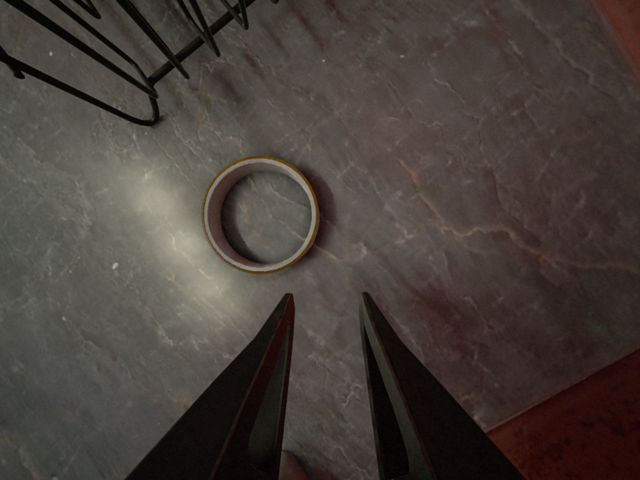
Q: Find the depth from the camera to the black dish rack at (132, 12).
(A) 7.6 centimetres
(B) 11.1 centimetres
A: (A) 7.6 centimetres
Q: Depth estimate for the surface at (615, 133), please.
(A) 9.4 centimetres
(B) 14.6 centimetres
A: (B) 14.6 centimetres
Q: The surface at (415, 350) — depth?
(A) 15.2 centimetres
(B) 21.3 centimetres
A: (A) 15.2 centimetres
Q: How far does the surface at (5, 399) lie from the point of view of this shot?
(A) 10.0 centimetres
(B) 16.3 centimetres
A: (B) 16.3 centimetres
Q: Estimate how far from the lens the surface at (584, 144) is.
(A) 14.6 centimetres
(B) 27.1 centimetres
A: (A) 14.6 centimetres
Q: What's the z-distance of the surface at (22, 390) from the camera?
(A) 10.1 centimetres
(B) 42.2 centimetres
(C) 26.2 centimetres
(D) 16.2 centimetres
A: (D) 16.2 centimetres
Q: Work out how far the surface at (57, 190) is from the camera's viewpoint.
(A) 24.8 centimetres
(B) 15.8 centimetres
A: (B) 15.8 centimetres
